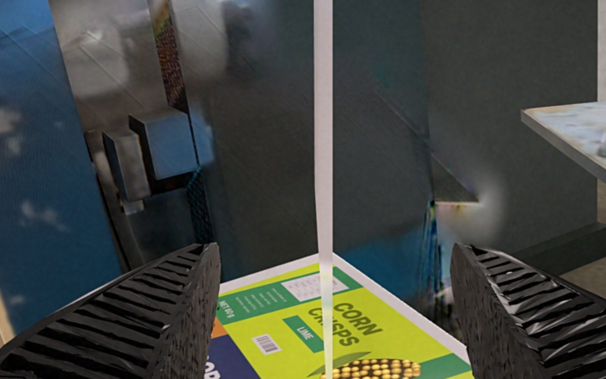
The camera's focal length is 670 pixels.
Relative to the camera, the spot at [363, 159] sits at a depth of 1.8 m.
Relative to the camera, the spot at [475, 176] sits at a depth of 2.0 m.
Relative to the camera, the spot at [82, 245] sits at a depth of 1.5 m.
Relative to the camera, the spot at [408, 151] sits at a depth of 1.9 m.
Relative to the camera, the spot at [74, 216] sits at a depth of 1.5 m.
